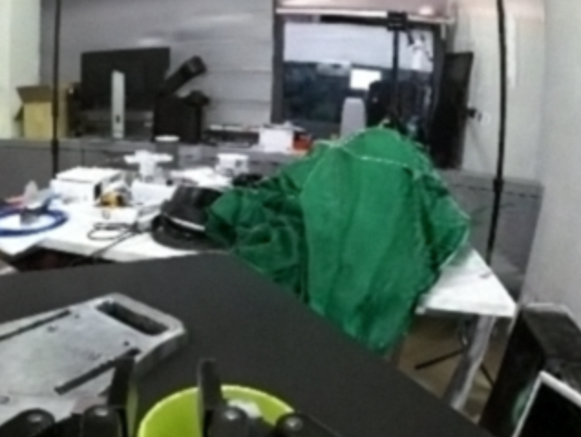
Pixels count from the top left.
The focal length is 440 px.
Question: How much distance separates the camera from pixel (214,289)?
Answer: Depth: 58.1 cm.

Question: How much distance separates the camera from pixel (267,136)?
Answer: Depth: 188.7 cm.

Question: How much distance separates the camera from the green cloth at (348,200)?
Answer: Depth: 73.7 cm.

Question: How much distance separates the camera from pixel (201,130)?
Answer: Depth: 195.8 cm.

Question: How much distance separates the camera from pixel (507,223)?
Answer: Depth: 181.5 cm.

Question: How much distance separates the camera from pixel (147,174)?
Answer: Depth: 115.9 cm.

